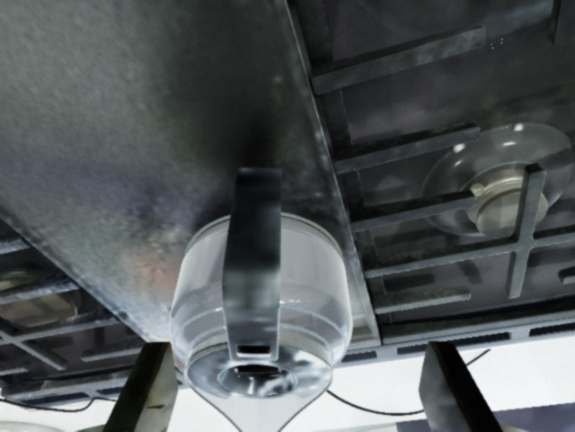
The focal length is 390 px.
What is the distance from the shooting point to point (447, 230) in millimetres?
373

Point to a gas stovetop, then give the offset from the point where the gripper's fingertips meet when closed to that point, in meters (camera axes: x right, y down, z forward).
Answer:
(312, 22), offset (0.009, -0.140, 0.077)

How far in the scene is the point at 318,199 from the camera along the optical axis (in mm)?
267

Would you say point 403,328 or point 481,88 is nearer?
point 481,88

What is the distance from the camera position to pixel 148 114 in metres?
0.22

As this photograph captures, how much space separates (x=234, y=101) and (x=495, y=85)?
19.1cm

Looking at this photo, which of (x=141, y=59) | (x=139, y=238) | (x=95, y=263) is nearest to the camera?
(x=141, y=59)

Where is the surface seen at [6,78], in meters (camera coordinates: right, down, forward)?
(-0.148, -0.072, 0.204)

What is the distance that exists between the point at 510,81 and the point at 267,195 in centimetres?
19.9

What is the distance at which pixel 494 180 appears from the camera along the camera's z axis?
31.4 cm

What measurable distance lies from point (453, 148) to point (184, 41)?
0.730ft

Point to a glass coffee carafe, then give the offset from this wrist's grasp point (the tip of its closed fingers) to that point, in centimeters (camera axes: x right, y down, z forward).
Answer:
(288, 327), offset (-0.3, 2.3, 10.2)

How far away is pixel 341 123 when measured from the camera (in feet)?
0.79

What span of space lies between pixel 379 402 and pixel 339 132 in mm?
529

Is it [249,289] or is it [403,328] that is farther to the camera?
[403,328]

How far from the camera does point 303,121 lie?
224 mm

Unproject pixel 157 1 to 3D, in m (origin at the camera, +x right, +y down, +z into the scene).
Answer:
(-0.060, -0.099, 0.179)

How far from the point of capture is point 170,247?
30.2 centimetres

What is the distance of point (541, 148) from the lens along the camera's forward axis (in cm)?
30.2
